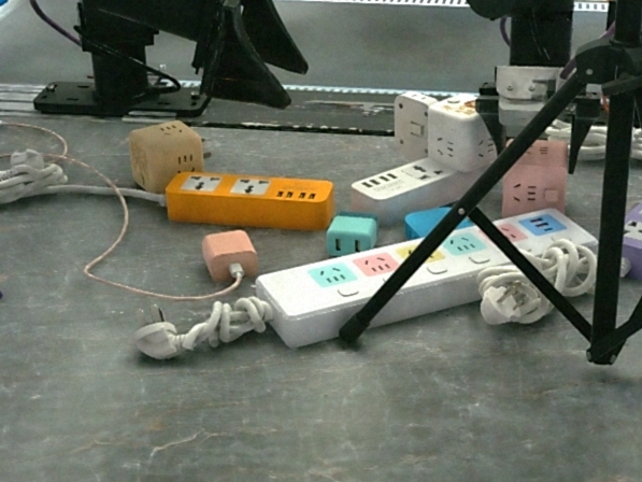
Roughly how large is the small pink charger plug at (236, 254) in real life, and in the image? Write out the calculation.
Actual size ≈ 4.5 cm
Edges: (205, 259), (255, 252)
Size in pixels = √((255 - 205)² + (259 - 252)²) = 50 px
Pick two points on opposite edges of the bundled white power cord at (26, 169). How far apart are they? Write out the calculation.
Actual size ≈ 3.9 cm
Edges: (21, 152), (33, 189)
Size in pixels = √((33 - 21)² + (189 - 152)²) = 39 px
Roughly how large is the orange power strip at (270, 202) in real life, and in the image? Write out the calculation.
Actual size ≈ 17.5 cm
Edges: (160, 195), (334, 206)
Size in pixels = √((334 - 160)² + (206 - 195)²) = 174 px
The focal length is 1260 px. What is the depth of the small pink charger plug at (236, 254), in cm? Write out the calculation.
Depth = focal length · actual size / size in pixels = 1260 · 4.5 / 50 = 113.4 cm
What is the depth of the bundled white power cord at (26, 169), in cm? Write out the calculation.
Depth = focal length · actual size / size in pixels = 1260 · 3.9 / 39 = 126.0 cm
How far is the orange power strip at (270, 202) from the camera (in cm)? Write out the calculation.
Depth = focal length · actual size / size in pixels = 1260 · 17.5 / 174 = 126.7 cm
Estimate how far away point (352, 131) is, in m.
1.424
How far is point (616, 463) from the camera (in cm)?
89.0
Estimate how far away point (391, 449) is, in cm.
90.4
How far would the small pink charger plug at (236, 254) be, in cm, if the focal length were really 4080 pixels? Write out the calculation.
Depth = focal length · actual size / size in pixels = 4080 · 4.5 / 50 = 367.2 cm
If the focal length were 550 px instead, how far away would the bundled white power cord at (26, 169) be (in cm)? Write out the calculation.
Depth = focal length · actual size / size in pixels = 550 · 3.9 / 39 = 55.0 cm
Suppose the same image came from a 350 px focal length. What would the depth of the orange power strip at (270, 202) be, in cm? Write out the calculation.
Depth = focal length · actual size / size in pixels = 350 · 17.5 / 174 = 35.2 cm
